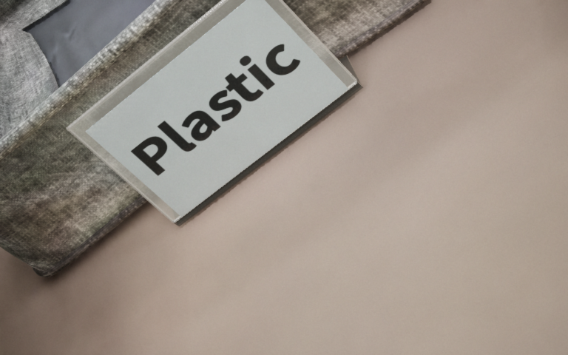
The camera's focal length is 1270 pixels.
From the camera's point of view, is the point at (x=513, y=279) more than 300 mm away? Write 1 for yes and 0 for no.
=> 1
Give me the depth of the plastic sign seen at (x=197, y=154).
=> About 646 mm from the camera.
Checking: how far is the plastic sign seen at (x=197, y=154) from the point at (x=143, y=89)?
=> Approximately 46 mm.
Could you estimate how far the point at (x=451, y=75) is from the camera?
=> I'd estimate 608 mm.
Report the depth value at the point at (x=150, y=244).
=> It's about 680 mm away.
